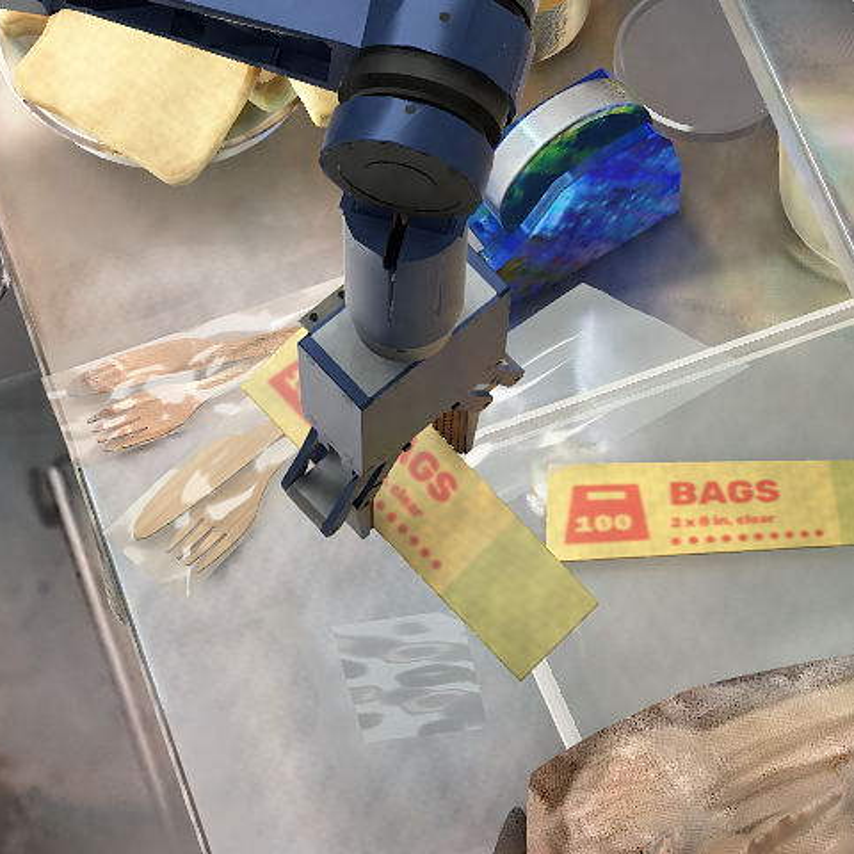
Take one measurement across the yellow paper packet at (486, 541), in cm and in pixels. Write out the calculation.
True span ≈ 5.2 cm
Endpoints: (434, 591), (515, 514)
Apparent span = √((515 − 434)² + (591 − 514)²) = 112 px
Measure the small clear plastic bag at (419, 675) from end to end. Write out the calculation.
True span ≈ 6.0 cm
Endpoints: (349, 685), (474, 668)
Apparent span = √((474 − 349)² + (685 − 668)²) = 126 px
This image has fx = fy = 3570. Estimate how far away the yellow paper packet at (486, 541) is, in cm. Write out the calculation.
Distance from the camera = focal length × true span / apparent span = 3570 × 5.2 / 112 = 165.8 cm
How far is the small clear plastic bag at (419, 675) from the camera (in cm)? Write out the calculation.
Distance from the camera = focal length × true span / apparent span = 3570 × 6.0 / 126 = 170.0 cm
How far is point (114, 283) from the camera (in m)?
1.802
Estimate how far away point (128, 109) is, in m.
1.767
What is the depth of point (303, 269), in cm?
181.0
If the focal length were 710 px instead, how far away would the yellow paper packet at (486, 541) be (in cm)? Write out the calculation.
Distance from the camera = focal length × true span / apparent span = 710 × 5.2 / 112 = 33.0 cm
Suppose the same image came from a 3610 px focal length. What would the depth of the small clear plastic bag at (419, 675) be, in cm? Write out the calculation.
Distance from the camera = focal length × true span / apparent span = 3610 × 6.0 / 126 = 171.9 cm
